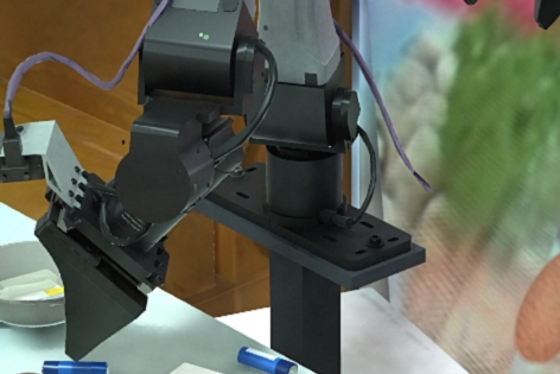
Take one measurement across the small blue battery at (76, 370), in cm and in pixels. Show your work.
True size ≈ 5.1 cm
Opposite edges: (41, 369), (109, 371)
Size in pixels = sqrt((109 - 41)^2 + (371 - 369)^2) = 68 px
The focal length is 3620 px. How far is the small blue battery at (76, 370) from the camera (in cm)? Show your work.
Depth = focal length * true size / size in pixels = 3620 * 5.1 / 68 = 271.5 cm
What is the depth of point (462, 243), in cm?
358.9
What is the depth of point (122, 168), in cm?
256.5
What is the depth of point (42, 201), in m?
3.464
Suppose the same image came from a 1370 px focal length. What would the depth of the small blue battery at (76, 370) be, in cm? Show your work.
Depth = focal length * true size / size in pixels = 1370 * 5.1 / 68 = 102.7 cm
